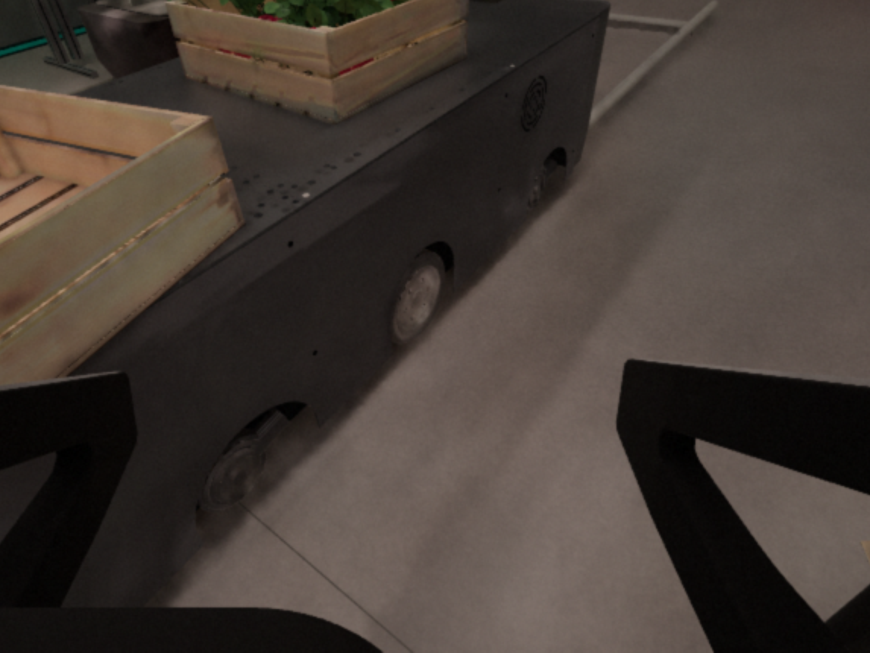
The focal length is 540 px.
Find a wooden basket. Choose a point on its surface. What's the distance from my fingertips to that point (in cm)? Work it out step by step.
Where the fingertips would meet: pixel (374, 400), depth ≈ 9.8 cm
Wooden basket: pixel (436, 23), depth ≈ 97.9 cm
Ahead = object depth - fingertip depth = 97.9 - 9.8 = 88.1 cm
Right of the fingertips ≈ 9.0 cm
Down from the fingertips ≈ -50.2 cm
Straight-line distance = sqrt(ahead^2 + right^2 + down^2) = sqrt(88.1^2 + 9.0^2 + (-50.2)^2) = 101.8 cm
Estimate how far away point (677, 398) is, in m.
0.078
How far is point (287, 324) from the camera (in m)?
0.760
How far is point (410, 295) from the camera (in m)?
1.040
